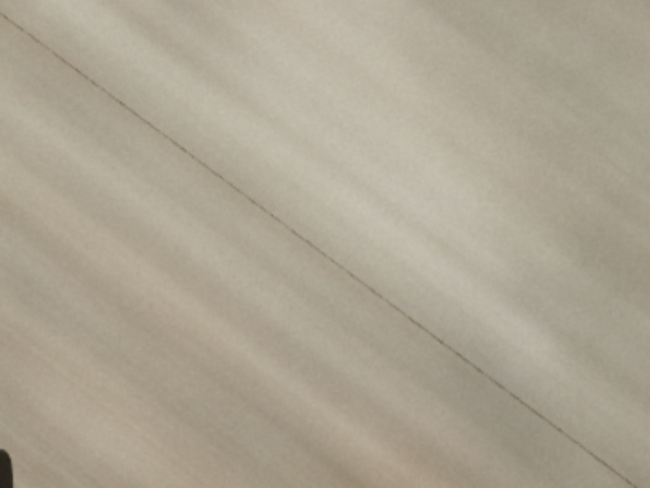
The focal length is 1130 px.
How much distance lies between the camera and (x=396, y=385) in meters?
0.235

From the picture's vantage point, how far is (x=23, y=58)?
0.795 ft

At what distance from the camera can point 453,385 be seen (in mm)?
229

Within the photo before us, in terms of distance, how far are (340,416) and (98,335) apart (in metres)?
0.060

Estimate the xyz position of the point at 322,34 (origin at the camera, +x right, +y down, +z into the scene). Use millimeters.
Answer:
(0, -40, 214)

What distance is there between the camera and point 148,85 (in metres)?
0.233

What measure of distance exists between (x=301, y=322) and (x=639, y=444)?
0.074 metres

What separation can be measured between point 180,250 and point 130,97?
34mm

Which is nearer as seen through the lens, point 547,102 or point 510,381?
point 547,102

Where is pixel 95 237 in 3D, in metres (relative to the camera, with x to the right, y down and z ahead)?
(-0.050, -0.001, 0.252)

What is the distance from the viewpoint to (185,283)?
0.809 feet

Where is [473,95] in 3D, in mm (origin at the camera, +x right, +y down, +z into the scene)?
(27, -27, 206)

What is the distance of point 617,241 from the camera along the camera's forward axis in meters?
0.205

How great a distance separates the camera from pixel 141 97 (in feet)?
0.769

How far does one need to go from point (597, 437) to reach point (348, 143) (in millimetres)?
76

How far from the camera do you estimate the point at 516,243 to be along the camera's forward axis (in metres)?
0.213

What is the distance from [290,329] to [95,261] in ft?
0.157

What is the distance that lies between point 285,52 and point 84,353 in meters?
0.091

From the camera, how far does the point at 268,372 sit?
0.246m
